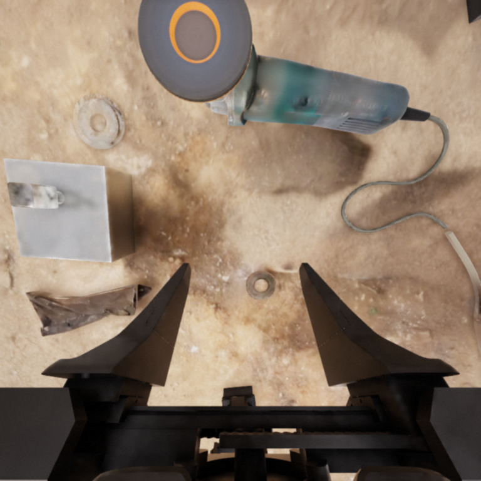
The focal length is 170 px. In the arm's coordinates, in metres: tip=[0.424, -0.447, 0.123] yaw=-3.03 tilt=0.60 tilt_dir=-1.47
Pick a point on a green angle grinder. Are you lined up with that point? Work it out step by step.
Green angle grinder: at (221, 56)
Going straight down, the gripper lands at: (241, 235)
Offset right in the picture ≈ -0.022 m
Offset up in the picture ≈ 0.189 m
Picture right, in the arm's axes = (cos(yaw), sin(yaw)) = (cos(-3.03), sin(-3.03)) = (-0.994, -0.111)
Picture up, in the arm's axes = (-sin(yaw), cos(yaw)) = (0.111, -0.994)
Move = offset right × picture right + offset up × picture up = -0.022 × (-0.994, -0.111) + 0.189 × (0.111, -0.994) = (0.043, -0.185) m
Goal = tip + move = (0.424, -0.447) + (0.043, -0.185) = (0.467, -0.632) m
Length of the move = √(0.043² + (-0.185)²) = 0.190 m
Lined up (within 0.02 m)? 0.190 ≥ 0.02, so no
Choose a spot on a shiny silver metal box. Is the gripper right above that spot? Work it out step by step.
Shiny silver metal box: at (79, 203)
Going straight down, the gripper lands at: (241, 235)
Offset right in the picture ≈ -0.221 m
Offset up in the picture ≈ 0.051 m
Picture right, in the arm's axes = (cos(yaw), sin(yaw)) = (cos(-3.03), sin(-3.03)) = (-0.994, -0.111)
Picture up, in the arm's axes = (-sin(yaw), cos(yaw)) = (0.111, -0.994)
Move = offset right × picture right + offset up × picture up = -0.221 × (-0.994, -0.111) + 0.051 × (0.111, -0.994) = (0.225, -0.026) m
Goal = tip + move = (0.424, -0.447) + (0.225, -0.026) = (0.649, -0.473) m
Length of the move = √(0.225² + (-0.026)²) = 0.226 m
Lined up (within 0.02 m)? 0.226 ≥ 0.02, so no
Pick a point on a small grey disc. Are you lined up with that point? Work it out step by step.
Small grey disc: at (262, 295)
Going straight down, the gripper lands at: (241, 235)
Offset right in the picture ≈ 0.038 m
Offset up in the picture ≈ -0.114 m
Picture right, in the arm's axes = (cos(yaw), sin(yaw)) = (cos(-3.03), sin(-3.03)) = (-0.994, -0.111)
Picture up, in the arm's axes = (-sin(yaw), cos(yaw)) = (0.111, -0.994)
Move = offset right × picture right + offset up × picture up = 0.038 × (-0.994, -0.111) + (-0.114) × (0.111, -0.994) = (-0.050, 0.109) m
Goal = tip + move = (0.424, -0.447) + (-0.050, 0.109) = (0.374, -0.338) m
Length of the move = √((-0.050)² + 0.109²) = 0.120 m
Lined up (within 0.02 m)? 0.120 ≥ 0.02, so no
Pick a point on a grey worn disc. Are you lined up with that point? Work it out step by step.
Grey worn disc: at (113, 135)
Going straight down, the gripper lands at: (241, 235)
Offset right in the picture ≈ -0.202 m
Offset up in the picture ≈ 0.155 m
Picture right, in the arm's axes = (cos(yaw), sin(yaw)) = (cos(-3.03), sin(-3.03)) = (-0.994, -0.111)
Picture up, in the arm's axes = (-sin(yaw), cos(yaw)) = (0.111, -0.994)
Move = offset right × picture right + offset up × picture up = -0.202 × (-0.994, -0.111) + 0.155 × (0.111, -0.994) = (0.218, -0.132) m
Goal = tip + move = (0.424, -0.447) + (0.218, -0.132) = (0.642, -0.579) m
Length of the move = √(0.218² + (-0.132)²) = 0.255 m
Lined up (within 0.02 m)? 0.255 ≥ 0.02, so no
